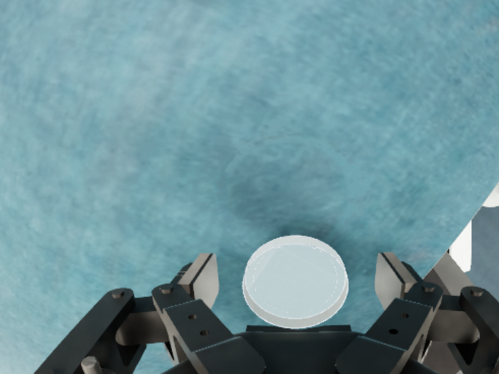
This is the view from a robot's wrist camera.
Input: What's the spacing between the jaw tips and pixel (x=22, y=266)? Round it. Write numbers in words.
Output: twenty-two centimetres
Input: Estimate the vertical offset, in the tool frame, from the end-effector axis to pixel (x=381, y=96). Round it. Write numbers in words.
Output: up nine centimetres
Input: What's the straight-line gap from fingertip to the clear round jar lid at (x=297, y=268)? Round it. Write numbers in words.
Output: two centimetres
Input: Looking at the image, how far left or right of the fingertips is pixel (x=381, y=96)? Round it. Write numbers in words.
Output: right four centimetres
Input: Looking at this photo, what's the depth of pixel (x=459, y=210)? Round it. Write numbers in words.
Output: sixteen centimetres
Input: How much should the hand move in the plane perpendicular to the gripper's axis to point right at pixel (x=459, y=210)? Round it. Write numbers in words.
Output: right ten centimetres, up three centimetres
